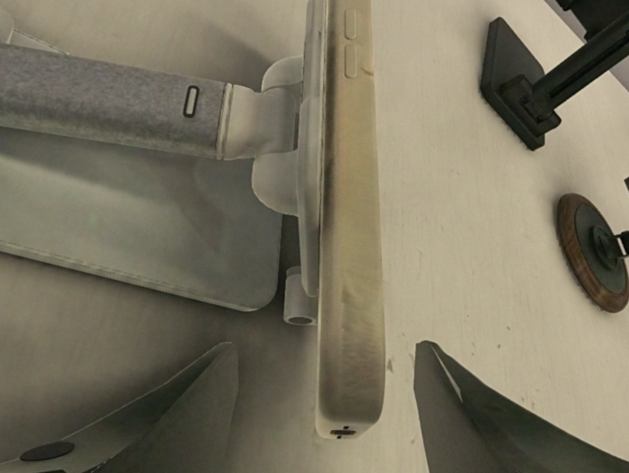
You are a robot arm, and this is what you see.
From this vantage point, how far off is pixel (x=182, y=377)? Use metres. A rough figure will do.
About 0.11 metres.

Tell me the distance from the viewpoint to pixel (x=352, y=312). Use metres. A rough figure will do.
About 0.10 metres.

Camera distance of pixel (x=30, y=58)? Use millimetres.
About 113 millimetres.

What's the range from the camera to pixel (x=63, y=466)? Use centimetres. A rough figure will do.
About 7 centimetres.

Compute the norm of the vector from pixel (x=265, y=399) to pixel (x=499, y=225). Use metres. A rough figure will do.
About 0.20 metres.

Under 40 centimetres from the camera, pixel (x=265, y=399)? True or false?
True.

